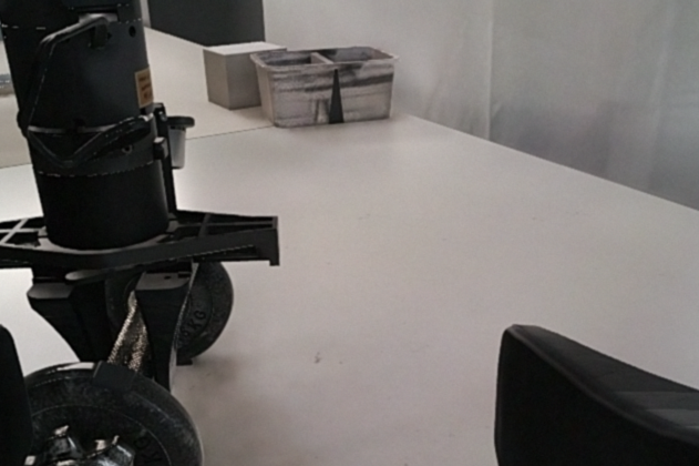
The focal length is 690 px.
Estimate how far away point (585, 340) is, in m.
0.47
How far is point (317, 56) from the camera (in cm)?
105.1
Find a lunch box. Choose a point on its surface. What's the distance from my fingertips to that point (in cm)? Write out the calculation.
Where the fingertips would meet: at (261, 381), depth: about 10.8 cm
Lunch box: at (294, 80), depth: about 96.5 cm
Ahead = object depth - fingertip depth = 96.5 - 10.8 = 85.7 cm
Right of the fingertips: about -4.6 cm
Down from the fingertips: about -34.2 cm
Straight-line distance = sqrt(ahead^2 + right^2 + down^2) = sqrt(85.7^2 + (-4.6)^2 + (-34.2)^2) = 92.4 cm
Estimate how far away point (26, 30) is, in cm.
26.8
